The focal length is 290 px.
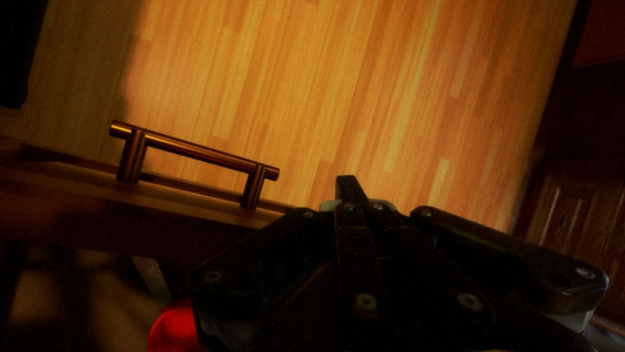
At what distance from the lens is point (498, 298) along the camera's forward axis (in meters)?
0.086

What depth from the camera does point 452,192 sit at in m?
1.420

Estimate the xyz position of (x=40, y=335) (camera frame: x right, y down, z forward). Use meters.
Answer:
(-0.204, 0.120, 0.200)

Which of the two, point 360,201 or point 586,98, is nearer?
point 360,201

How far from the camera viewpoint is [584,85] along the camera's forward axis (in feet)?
4.683

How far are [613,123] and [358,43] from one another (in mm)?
1092

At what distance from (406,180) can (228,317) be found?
1.282 m

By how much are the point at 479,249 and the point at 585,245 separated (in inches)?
61.32

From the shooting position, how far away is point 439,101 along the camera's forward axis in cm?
132.4

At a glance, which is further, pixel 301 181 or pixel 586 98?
pixel 586 98

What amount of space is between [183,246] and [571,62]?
6.768ft

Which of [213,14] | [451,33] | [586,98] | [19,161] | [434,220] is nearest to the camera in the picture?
[434,220]

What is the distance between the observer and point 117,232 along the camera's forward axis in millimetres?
110

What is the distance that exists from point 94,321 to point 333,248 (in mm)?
218

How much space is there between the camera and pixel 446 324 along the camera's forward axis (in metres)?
0.076

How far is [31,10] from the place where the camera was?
24.52 inches

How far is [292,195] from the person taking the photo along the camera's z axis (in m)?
1.071

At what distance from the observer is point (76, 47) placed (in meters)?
0.753

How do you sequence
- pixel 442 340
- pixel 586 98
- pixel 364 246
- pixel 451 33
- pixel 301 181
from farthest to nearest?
1. pixel 586 98
2. pixel 451 33
3. pixel 301 181
4. pixel 364 246
5. pixel 442 340

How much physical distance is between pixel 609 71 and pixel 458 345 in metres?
1.831

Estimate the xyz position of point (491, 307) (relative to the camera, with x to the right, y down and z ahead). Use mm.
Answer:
(43, 33, 75)

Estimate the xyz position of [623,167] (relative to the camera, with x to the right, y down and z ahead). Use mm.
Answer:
(1198, -26, 1250)

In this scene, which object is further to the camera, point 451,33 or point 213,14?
point 451,33
